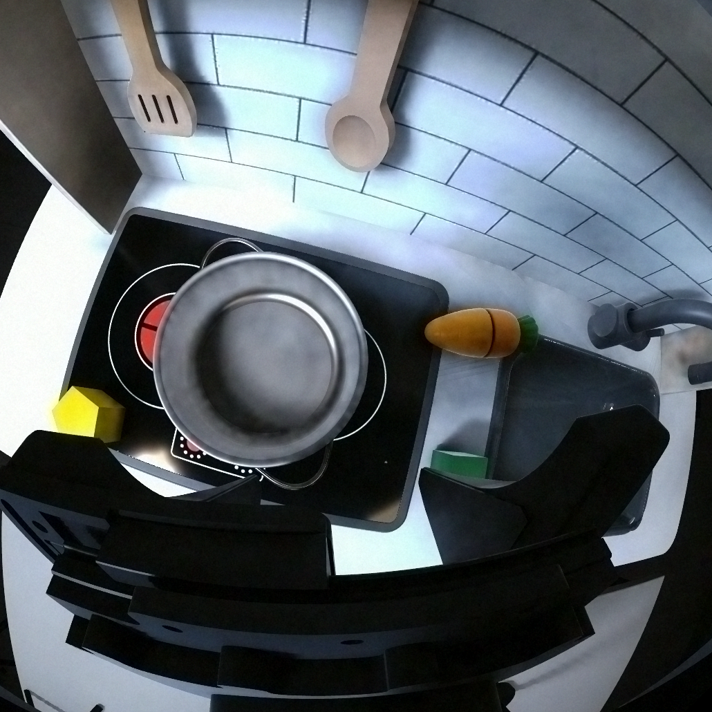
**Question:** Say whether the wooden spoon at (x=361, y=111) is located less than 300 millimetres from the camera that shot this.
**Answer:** Yep

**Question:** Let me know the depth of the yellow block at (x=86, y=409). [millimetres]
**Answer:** About 174 millimetres

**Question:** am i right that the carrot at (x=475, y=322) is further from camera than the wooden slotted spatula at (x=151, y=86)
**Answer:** Yep

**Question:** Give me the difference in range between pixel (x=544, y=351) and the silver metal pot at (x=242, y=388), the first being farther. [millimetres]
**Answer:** About 56 millimetres

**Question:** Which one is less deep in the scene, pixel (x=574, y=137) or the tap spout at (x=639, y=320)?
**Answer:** Pixel (x=574, y=137)

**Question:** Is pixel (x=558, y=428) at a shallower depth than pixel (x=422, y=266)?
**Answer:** Nope

